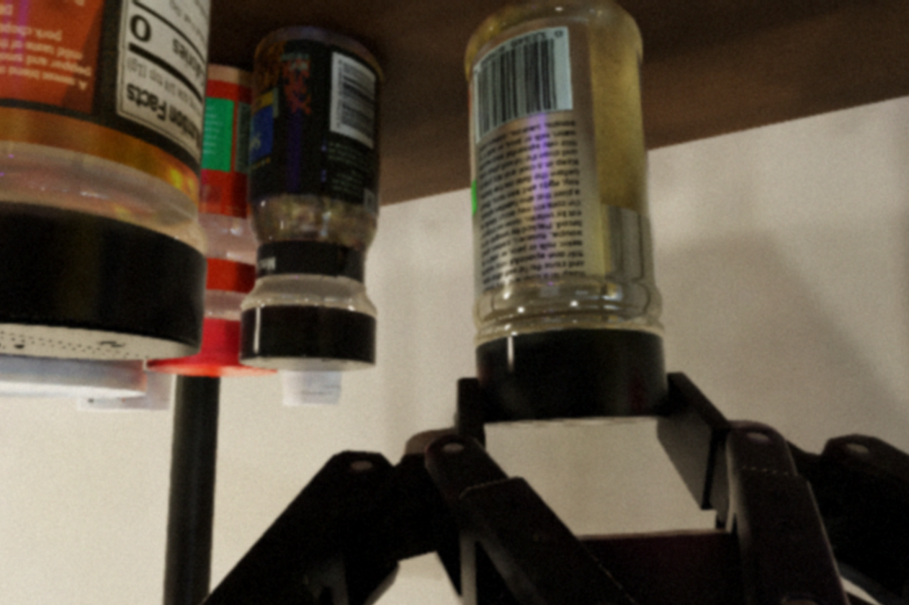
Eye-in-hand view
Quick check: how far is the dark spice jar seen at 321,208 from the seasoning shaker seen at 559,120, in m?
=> 0.106
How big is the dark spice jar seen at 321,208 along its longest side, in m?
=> 0.109
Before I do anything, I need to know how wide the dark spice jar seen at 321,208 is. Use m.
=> 0.050
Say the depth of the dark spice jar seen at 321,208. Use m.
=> 0.217
